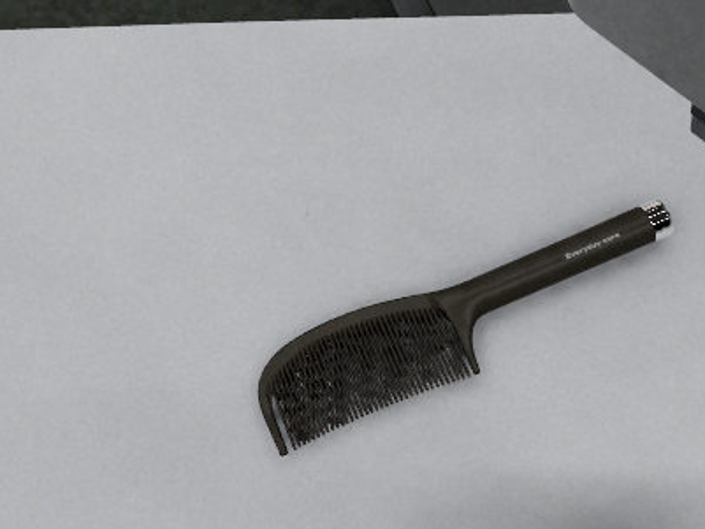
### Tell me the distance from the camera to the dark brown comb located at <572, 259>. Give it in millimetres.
approx. 441 millimetres

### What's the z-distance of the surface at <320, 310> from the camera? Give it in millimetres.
approx. 468 millimetres

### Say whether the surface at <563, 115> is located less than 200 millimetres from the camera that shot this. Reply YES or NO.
NO

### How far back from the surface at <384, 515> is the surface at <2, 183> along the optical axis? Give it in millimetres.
approx. 78 millimetres

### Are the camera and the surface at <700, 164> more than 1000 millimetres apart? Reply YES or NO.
NO

